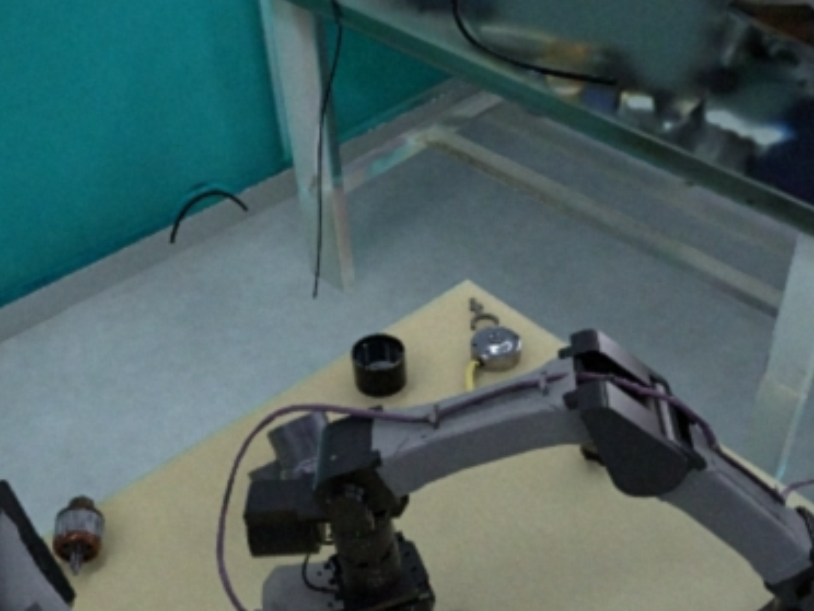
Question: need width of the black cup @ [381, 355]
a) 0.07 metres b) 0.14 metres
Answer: a

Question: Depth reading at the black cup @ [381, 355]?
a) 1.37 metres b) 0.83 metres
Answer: a

